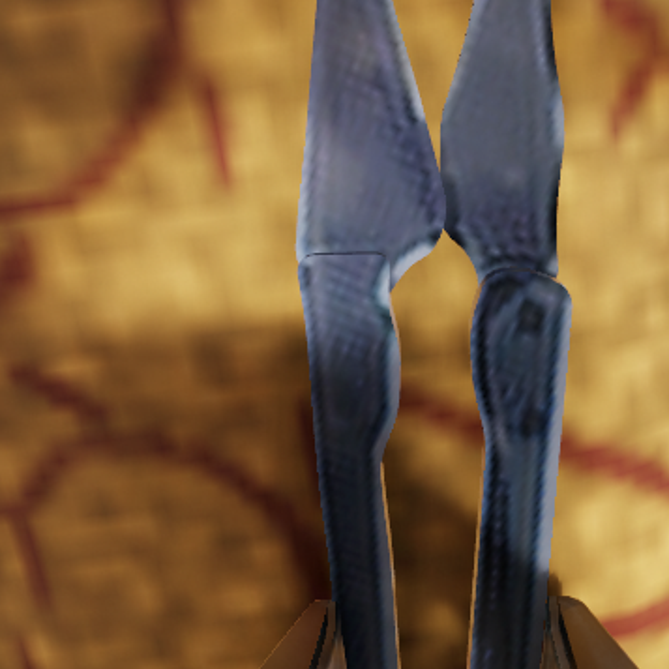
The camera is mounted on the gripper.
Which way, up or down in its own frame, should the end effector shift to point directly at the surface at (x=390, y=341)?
up
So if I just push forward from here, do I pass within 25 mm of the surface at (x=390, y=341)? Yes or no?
no
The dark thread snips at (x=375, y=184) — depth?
~86 mm
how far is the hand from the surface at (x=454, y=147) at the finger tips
~58 mm
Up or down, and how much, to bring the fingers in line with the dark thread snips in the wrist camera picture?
53 mm up
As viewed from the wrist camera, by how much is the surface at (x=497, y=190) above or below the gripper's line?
52 mm up
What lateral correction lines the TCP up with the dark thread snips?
6 mm to the left
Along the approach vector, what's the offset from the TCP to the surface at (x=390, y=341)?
~5 mm
